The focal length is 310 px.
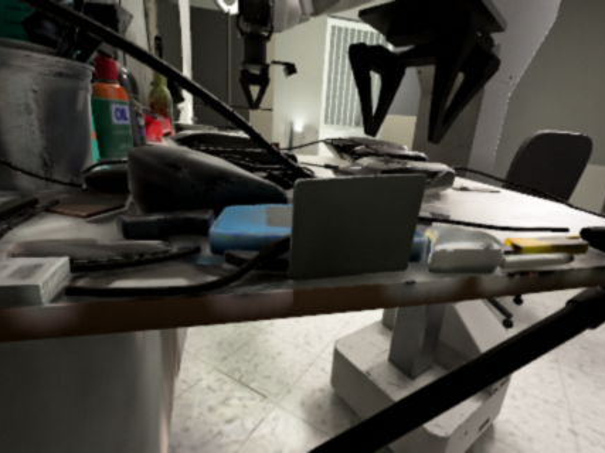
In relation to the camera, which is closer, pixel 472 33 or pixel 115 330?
pixel 115 330

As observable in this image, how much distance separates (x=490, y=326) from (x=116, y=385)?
1.165m

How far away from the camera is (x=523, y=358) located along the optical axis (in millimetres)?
285

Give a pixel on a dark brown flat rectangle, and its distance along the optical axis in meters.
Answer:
(87,200), 0.218 meters

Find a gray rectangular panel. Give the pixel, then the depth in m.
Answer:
(339, 211), 0.125 m

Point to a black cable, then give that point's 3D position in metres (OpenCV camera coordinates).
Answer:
(200, 94), at (-0.032, -0.042, 0.100)

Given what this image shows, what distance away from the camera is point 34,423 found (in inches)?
14.01

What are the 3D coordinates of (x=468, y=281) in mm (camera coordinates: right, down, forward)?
(78, 26, 144)

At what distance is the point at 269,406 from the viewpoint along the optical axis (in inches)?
48.62

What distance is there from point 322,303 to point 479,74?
233mm

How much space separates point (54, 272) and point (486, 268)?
7.00 inches

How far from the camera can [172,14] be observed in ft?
4.159

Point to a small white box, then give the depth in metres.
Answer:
[29, 283], 0.105 metres

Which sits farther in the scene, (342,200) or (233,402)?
(233,402)

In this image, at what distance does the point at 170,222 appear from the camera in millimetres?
162

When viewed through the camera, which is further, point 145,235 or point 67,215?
point 67,215

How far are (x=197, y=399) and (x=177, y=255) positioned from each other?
4.416 ft

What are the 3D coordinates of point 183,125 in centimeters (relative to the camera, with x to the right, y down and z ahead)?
(-38.4, -32.8, 103.3)

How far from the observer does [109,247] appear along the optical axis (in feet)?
0.471

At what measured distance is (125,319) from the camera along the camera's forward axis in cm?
11.4

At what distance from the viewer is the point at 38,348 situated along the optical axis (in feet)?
1.200
